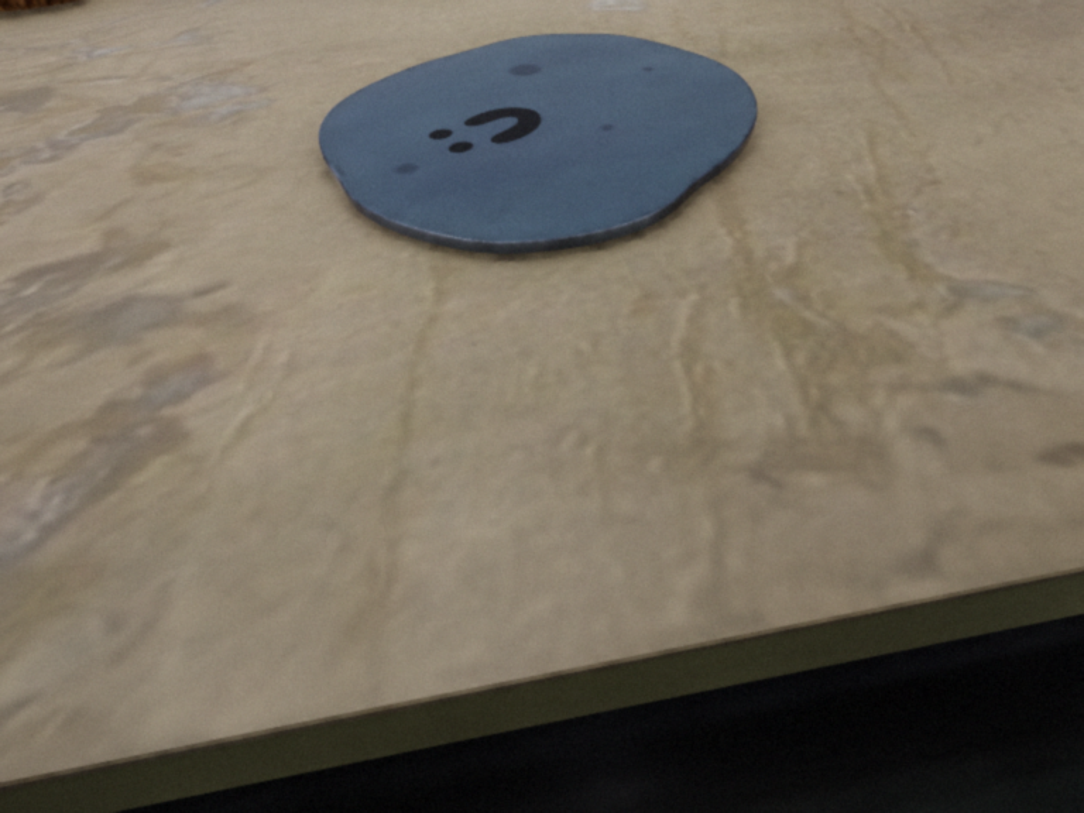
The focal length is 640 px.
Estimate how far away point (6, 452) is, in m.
0.075
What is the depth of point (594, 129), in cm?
11.8
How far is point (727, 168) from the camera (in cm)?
11.0
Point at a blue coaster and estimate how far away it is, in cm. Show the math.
Position in the image: (542, 143)
Opposite edges: (330, 173), (757, 112)
Span in the image = sqrt((757 - 330)^2 + (173 - 112)^2) = 431 px
True span: about 7.8 cm
Depth = focal length * true span / span in the image = 640 * 7.8 / 431 = 11.6 cm
